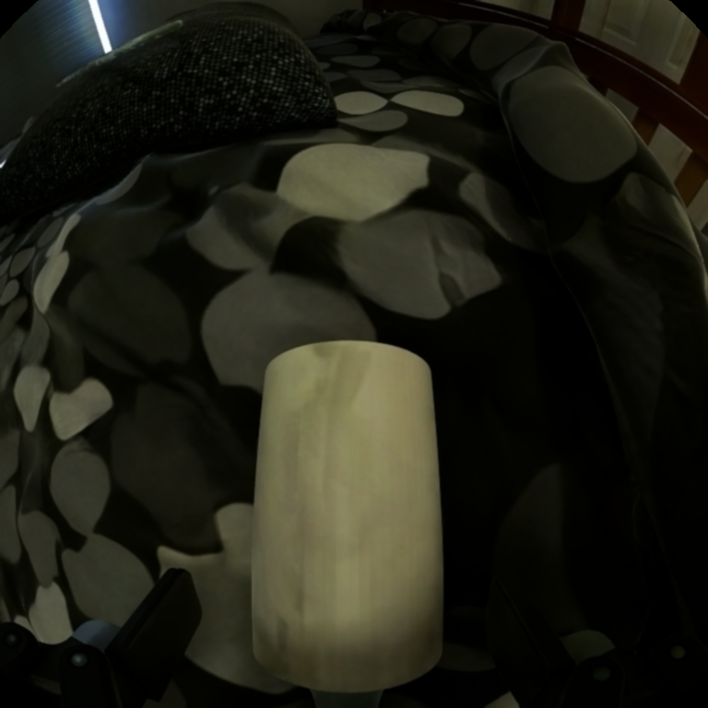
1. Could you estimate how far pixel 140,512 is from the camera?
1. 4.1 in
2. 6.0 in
1.
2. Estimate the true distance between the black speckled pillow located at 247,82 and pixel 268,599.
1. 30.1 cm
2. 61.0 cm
1.
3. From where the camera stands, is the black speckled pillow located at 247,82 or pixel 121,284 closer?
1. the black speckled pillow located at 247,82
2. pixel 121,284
2.
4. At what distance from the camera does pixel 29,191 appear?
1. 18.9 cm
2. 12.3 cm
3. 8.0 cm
1.
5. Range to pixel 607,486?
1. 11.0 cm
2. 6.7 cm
1.
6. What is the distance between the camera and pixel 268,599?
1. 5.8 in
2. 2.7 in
2.
